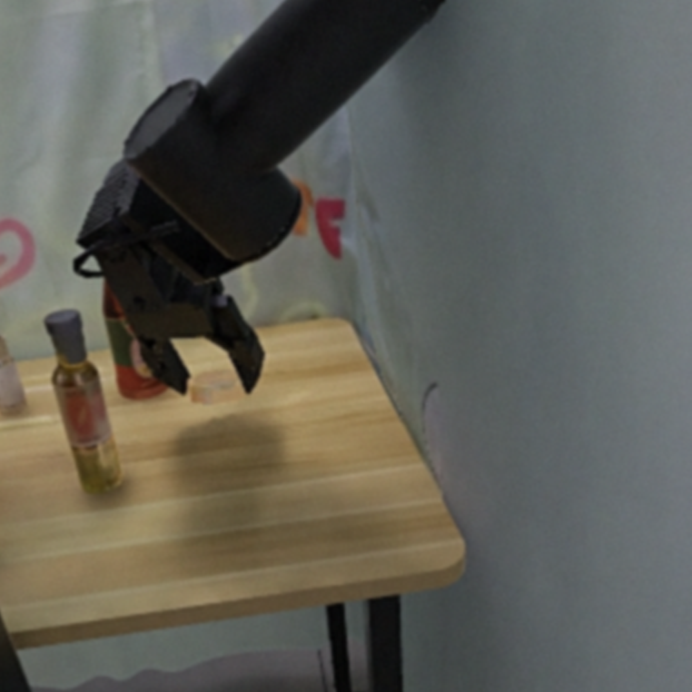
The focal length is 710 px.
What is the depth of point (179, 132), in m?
0.467
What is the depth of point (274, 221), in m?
0.523
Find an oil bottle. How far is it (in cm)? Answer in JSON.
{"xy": [96, 446], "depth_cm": 68.9}
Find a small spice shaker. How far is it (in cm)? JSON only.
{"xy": [7, 392], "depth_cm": 87.2}
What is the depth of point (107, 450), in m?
0.699
